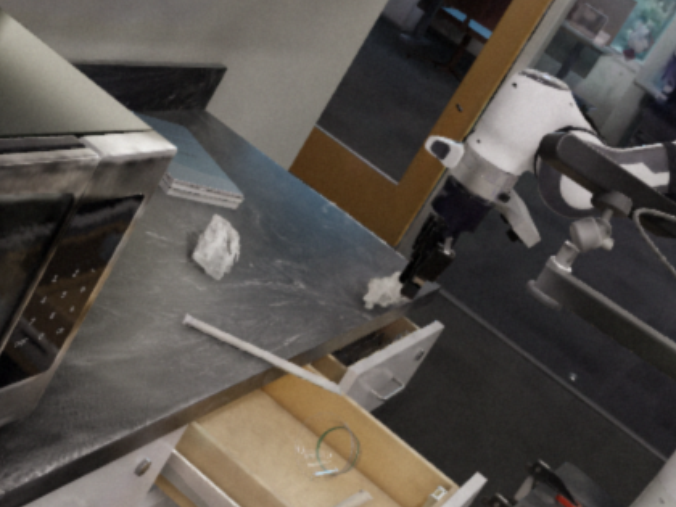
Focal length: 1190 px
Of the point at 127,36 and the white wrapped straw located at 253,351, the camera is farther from the point at 127,36.
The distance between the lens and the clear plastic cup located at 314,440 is 176 cm.
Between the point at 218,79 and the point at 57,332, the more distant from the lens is the point at 218,79.
